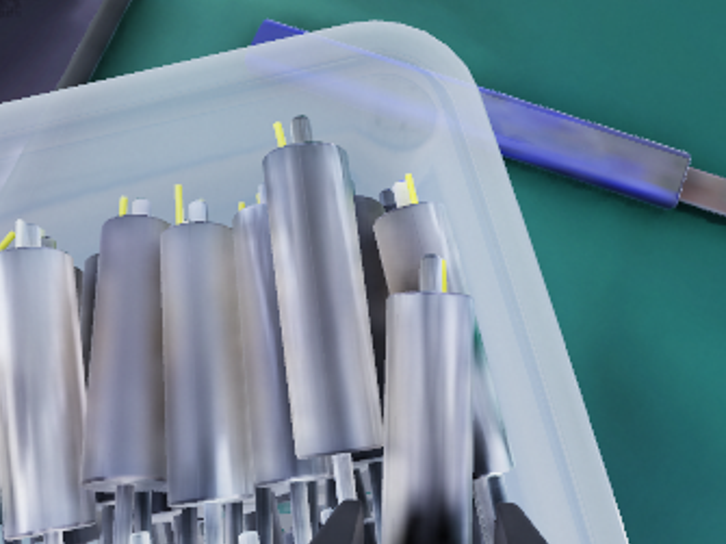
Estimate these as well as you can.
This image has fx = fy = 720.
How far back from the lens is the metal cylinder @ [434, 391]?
10.9 centimeters
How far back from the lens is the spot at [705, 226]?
19.1 centimeters
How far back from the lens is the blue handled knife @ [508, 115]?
19.7 centimeters
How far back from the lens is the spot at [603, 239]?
19.2 centimeters
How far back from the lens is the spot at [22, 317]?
13.0 centimeters
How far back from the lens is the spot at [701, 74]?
20.7 centimeters
